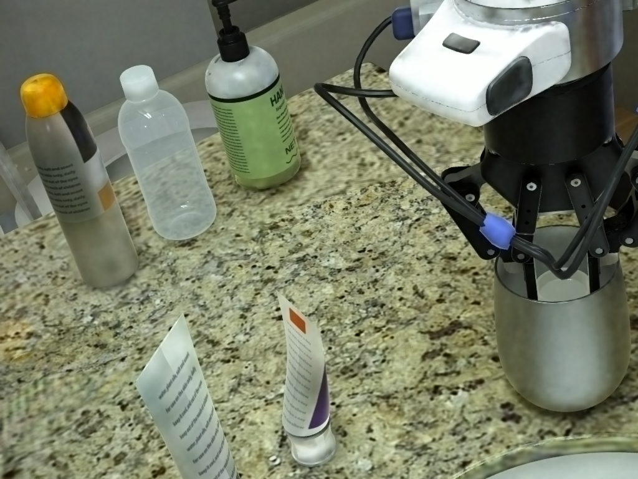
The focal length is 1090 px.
Measured point to point, the white tube seen at [177, 382] and the clear plastic bottle seen at [172, 173] are 336 millimeters apart.
The real width of the clear plastic bottle seen at [172, 173] is roughly 58 millimeters.
The estimated width of the spray bottle seen at [101, 221] is 52 millimeters.
